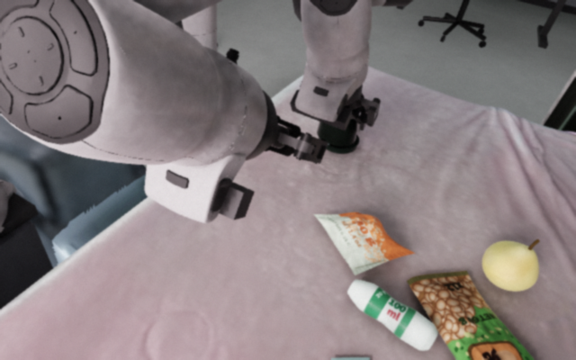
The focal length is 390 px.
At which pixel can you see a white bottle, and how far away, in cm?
(381,309), 48.6 cm

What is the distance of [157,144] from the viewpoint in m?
0.207

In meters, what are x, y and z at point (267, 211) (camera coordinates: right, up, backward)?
(-0.032, -0.050, -0.630)

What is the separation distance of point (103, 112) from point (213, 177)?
134 mm

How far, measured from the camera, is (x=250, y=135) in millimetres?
299

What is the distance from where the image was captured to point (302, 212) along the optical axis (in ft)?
2.090

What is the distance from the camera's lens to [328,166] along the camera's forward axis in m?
0.737

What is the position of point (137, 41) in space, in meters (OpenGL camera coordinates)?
(-0.066, 0.061, -0.173)

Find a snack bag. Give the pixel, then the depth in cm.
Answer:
[475, 317], 49.9 cm

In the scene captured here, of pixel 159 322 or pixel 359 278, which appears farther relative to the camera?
pixel 359 278

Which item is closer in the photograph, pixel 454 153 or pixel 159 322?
pixel 159 322

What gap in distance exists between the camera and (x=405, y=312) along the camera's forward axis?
1.571 ft

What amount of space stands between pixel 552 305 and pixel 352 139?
0.406 m

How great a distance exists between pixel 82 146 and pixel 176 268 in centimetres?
37.5

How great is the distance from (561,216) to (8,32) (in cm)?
83.1

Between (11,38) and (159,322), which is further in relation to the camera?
(159,322)

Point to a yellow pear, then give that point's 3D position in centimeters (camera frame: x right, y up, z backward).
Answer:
(521, 274), at (31.6, -12.7, -53.2)

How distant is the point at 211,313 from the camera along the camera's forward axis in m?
0.486

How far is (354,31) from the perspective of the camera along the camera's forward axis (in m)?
0.459

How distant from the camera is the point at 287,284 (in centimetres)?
53.1
